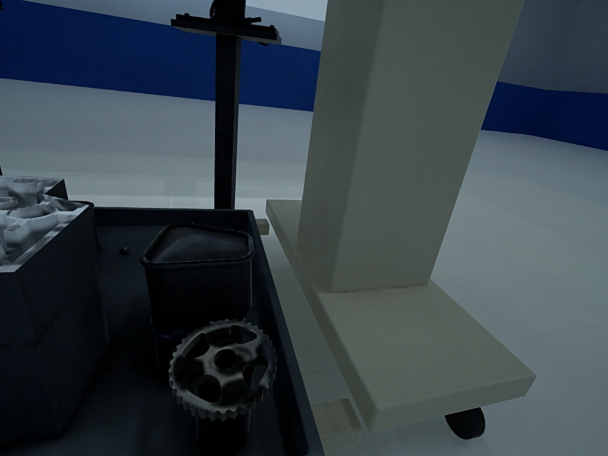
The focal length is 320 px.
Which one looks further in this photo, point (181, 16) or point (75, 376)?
point (181, 16)

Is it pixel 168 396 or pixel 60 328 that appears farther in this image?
pixel 168 396

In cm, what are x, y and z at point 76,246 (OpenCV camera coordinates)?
(-22.7, 1.9, 32.0)

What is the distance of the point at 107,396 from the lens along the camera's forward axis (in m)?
0.348

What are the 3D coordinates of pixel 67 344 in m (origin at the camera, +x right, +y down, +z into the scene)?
(-0.226, 0.112, 0.308)

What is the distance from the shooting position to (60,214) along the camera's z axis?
0.324m

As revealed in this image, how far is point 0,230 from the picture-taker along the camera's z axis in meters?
0.313

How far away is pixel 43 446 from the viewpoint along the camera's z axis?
29.7cm

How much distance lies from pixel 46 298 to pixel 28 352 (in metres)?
0.044

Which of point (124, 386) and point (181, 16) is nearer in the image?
point (124, 386)

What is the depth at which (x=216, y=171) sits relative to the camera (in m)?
0.766

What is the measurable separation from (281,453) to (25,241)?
0.316 metres

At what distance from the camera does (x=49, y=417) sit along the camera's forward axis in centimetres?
29.2

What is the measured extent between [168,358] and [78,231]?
0.539 feet

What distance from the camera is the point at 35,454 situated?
291 mm

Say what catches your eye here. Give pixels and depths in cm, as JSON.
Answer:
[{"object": "camshaft sprocket", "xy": [186, 377], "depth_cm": 26.5}, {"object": "black cover", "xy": [173, 268], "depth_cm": 32.3}]

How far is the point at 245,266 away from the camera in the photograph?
352mm

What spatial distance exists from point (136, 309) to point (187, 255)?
19.3 centimetres
